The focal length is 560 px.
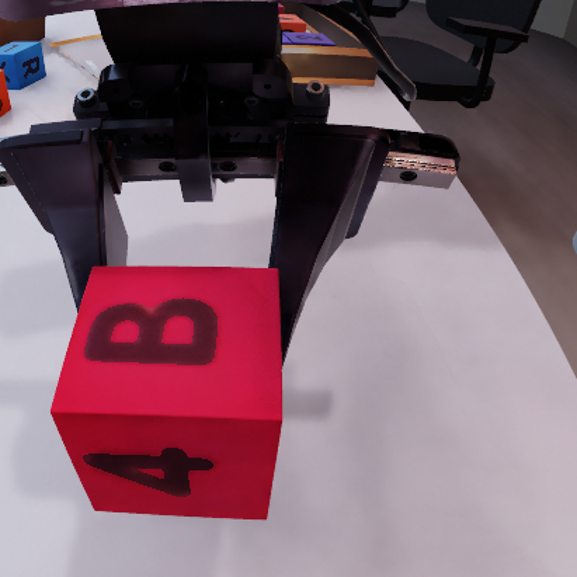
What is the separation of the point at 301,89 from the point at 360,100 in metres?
0.458

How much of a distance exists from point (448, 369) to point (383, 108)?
0.386 meters

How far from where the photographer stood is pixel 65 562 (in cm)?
20.2

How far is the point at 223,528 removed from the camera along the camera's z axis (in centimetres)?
22.5

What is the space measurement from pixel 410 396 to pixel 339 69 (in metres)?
0.464

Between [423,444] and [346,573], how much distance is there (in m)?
0.083

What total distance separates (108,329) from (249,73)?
0.300 feet

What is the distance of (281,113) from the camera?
18.7cm

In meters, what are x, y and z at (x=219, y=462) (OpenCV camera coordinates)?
(-0.016, 0.041, 0.127)

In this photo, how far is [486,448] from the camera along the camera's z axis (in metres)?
0.276

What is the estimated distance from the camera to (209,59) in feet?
0.539

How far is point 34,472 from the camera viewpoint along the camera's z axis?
0.768ft

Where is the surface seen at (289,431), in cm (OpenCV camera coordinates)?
(0.1, 7.0, 26.9)

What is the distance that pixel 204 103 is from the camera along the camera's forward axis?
16.3 cm

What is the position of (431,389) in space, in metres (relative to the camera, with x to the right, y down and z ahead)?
(0.080, 0.053, 0.302)

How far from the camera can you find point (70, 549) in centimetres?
20.7

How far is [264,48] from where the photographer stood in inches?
6.47
